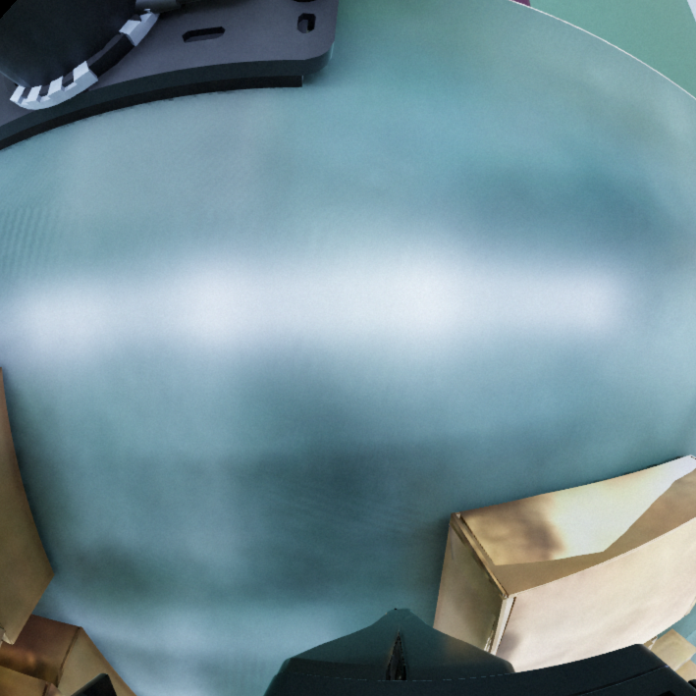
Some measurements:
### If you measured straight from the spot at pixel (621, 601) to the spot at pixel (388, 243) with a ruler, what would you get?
About 0.190 metres, straight-line.

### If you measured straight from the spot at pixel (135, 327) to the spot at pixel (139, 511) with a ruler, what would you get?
About 0.079 metres, straight-line.

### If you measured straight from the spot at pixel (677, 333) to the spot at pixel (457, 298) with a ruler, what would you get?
About 0.149 metres, straight-line.

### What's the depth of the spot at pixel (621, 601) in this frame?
About 0.105 metres.

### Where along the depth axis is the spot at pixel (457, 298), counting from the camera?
It's roughly 0.134 metres from the lens.

